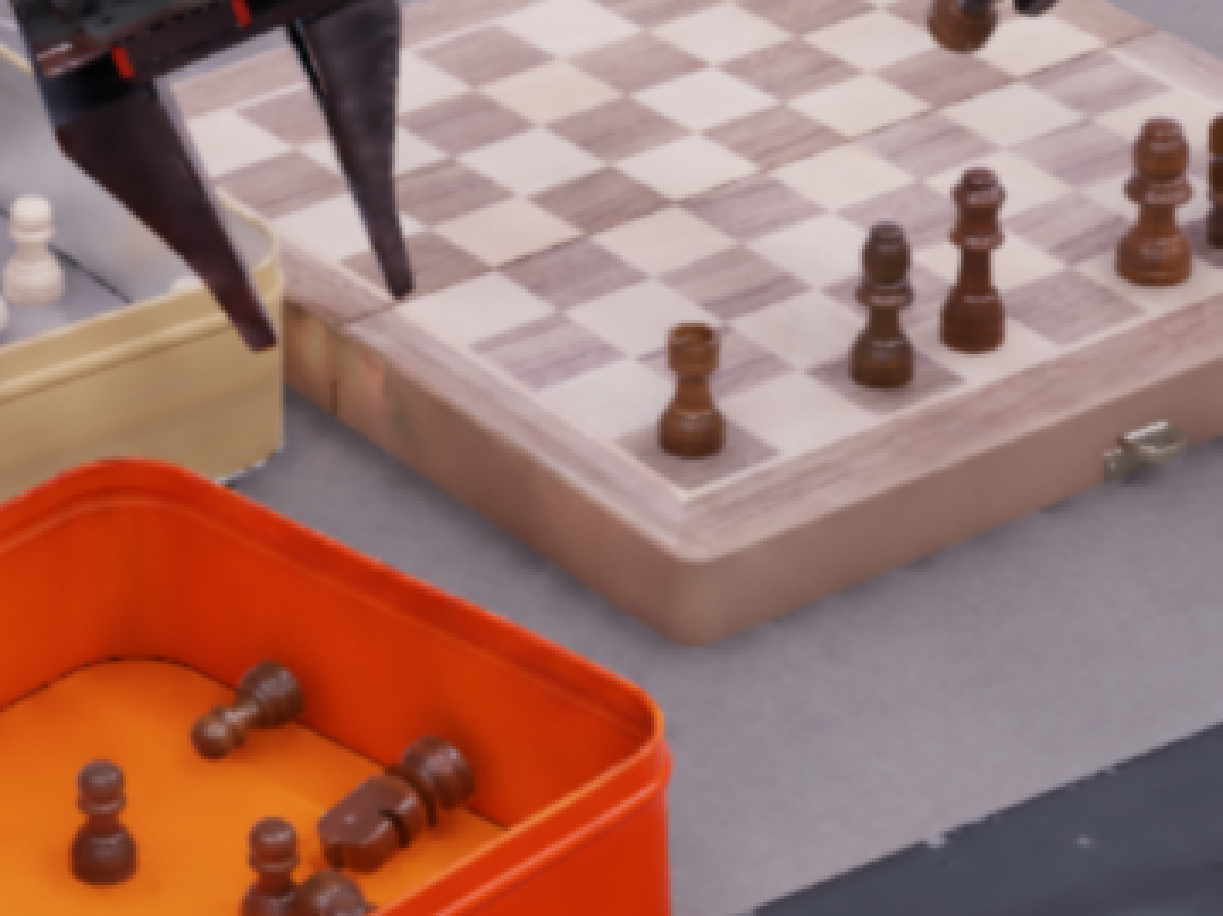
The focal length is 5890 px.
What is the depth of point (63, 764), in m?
1.388
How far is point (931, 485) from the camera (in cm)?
146.0
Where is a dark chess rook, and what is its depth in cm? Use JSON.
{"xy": [689, 430], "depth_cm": 146.0}
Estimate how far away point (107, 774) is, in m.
1.334
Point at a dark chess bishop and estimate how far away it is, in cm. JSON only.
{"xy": [873, 362], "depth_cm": 148.8}
